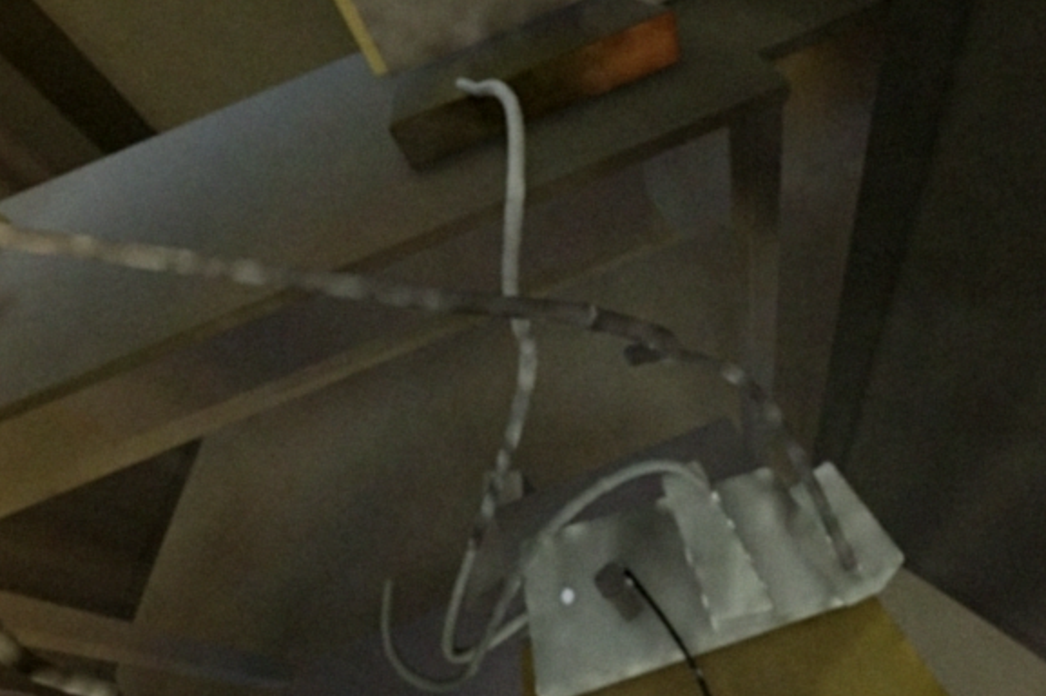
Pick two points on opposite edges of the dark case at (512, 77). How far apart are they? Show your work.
True span: about 22.2 cm
Edge pixels: (388, 129), (674, 11)
Span in pixels = sqrt((674 - 388)^2 + (129 - 11)^2) = 309 px
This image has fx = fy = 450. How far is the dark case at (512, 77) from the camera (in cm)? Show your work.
Depth = focal length * true span / span in pixels = 450 * 22.2 / 309 = 32.3 cm
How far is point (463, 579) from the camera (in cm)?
30.8
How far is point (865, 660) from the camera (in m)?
0.26
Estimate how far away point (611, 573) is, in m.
0.25
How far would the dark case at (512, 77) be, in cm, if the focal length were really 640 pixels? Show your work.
Depth = focal length * true span / span in pixels = 640 * 22.2 / 309 = 46.0 cm
